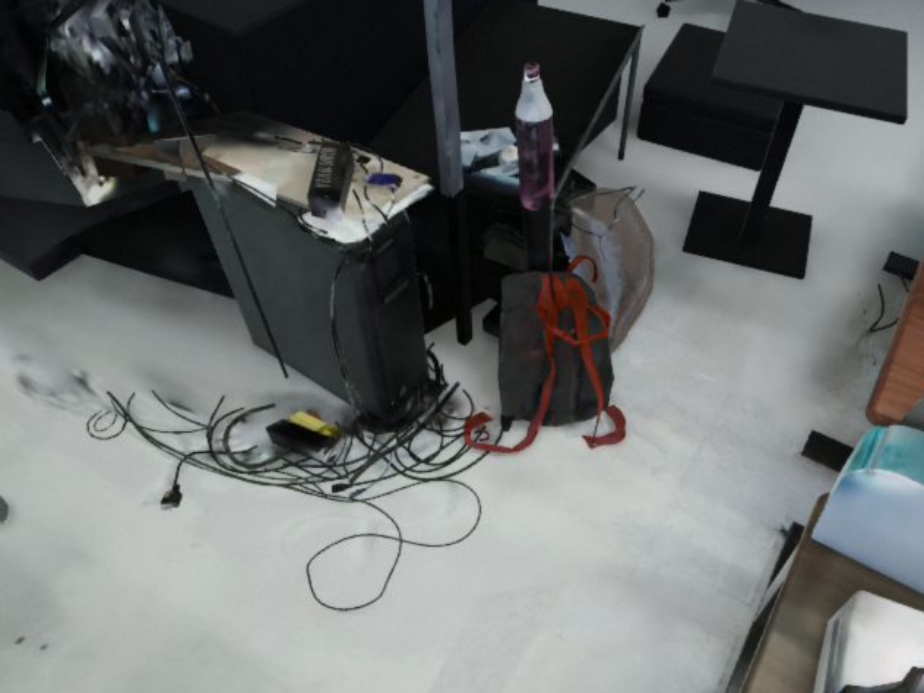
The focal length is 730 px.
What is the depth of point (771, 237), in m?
2.19
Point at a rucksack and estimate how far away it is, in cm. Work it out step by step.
Location: (553, 353)
Endpoints: (521, 272), (544, 426)
Size in the image = sqrt((544 - 521)^2 + (426 - 272)^2) = 156 px
Real size ≈ 36.3 cm
Distance from the camera = focal length * real size / size in the image = 730 * 36.3 / 156 = 169.9 cm
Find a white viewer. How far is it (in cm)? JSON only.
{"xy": [875, 648], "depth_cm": 74.4}
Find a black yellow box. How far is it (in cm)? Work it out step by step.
Location: (297, 433)
Endpoints: (277, 421), (341, 447)
Size in the image = sqrt((341 - 277)^2 + (447 - 421)^2) = 69 px
Real size ≈ 15.1 cm
Distance from the camera = focal length * real size / size in the image = 730 * 15.1 / 69 = 159.8 cm
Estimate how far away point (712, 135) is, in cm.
237.2
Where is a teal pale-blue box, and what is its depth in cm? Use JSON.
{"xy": [894, 528], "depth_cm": 82.9}
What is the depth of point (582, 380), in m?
1.73
